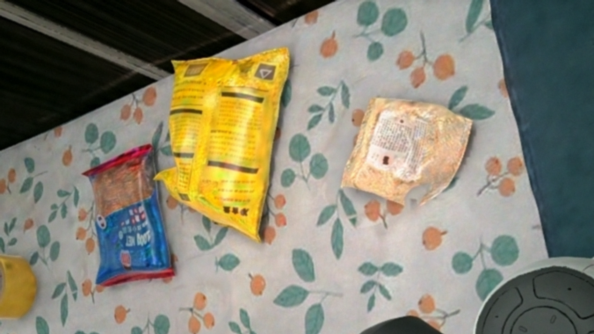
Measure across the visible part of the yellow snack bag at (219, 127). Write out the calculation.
Real size: about 19.9 cm
Edge pixels: (205, 216), (230, 59)
Size in the image = sqrt((230 - 205)^2 + (216 - 59)^2) = 159 px
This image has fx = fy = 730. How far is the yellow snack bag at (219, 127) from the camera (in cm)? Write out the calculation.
Distance from the camera = focal length * real size / size in the image = 730 * 19.9 / 159 = 91.4 cm
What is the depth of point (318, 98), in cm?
88.8
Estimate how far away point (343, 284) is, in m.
0.84
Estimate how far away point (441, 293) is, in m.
0.77
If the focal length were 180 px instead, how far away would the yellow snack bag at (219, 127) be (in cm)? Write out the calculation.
Distance from the camera = focal length * real size / size in the image = 180 * 19.9 / 159 = 22.5 cm
